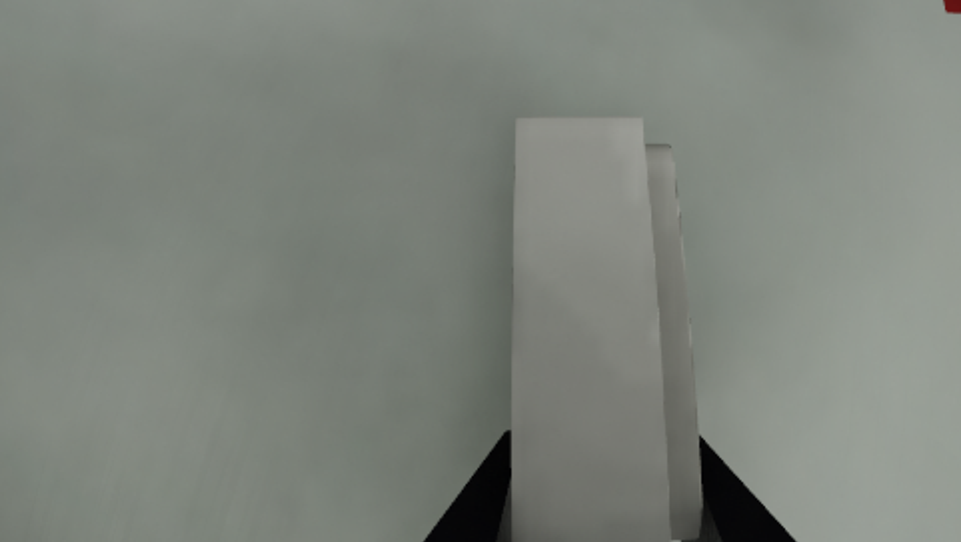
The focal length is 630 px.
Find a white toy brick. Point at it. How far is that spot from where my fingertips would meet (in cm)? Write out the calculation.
Where the fingertips would meet: at (599, 447), depth ≈ 9.4 cm
White toy brick: at (592, 313), depth ≈ 8.2 cm
Ahead = object depth − fingertip depth = 8.2 − 9.4 = -1.2 cm
Right of the fingertips ≈ -0.2 cm
Down from the fingertips ≈ -2.2 cm
Distance = √(ahead² + right² + down²) = √((-1.2)² + (-0.2)² + (-2.2)²) = 2.5 cm
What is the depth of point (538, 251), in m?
0.09
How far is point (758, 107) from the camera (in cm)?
17.6
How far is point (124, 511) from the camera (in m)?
0.14
